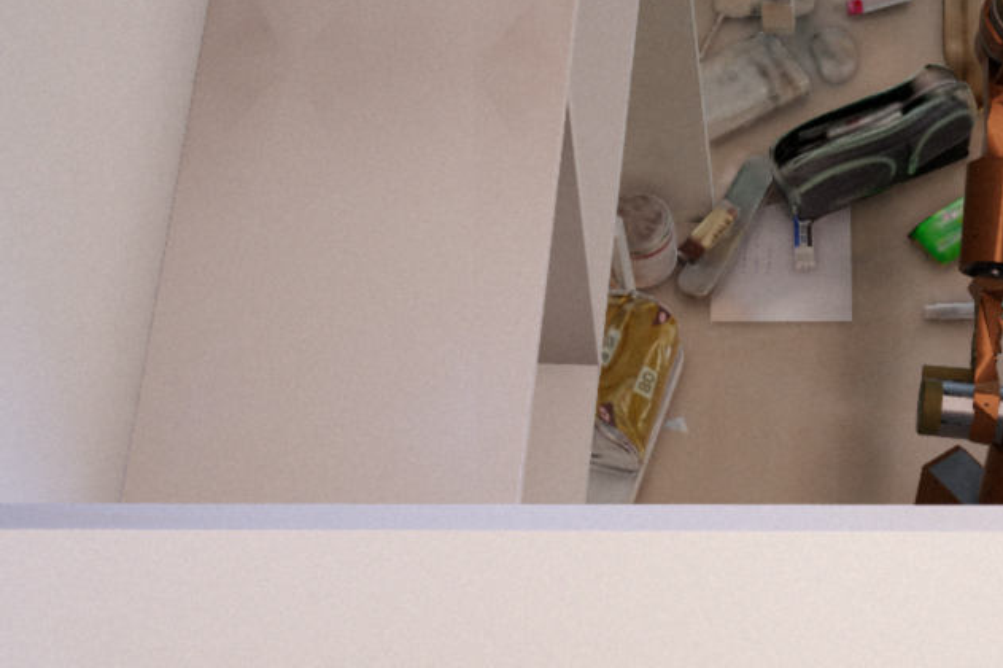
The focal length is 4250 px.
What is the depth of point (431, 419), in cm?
294.0
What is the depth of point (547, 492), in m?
3.355
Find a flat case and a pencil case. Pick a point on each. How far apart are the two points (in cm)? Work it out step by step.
Flat case: at (755, 191), depth ≈ 427.7 cm
Pencil case: at (857, 155), depth ≈ 420.8 cm
Gap across the image ≈ 10.4 cm
Depth gap = 427.7 − 420.8 = 6.9 cm
Straight-line distance = √(gap across the image² + depth gap²) = √(10.4² + 6.9²) = 12.5 cm
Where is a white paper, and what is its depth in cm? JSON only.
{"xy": [798, 291], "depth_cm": 421.9}
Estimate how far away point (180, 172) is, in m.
3.076
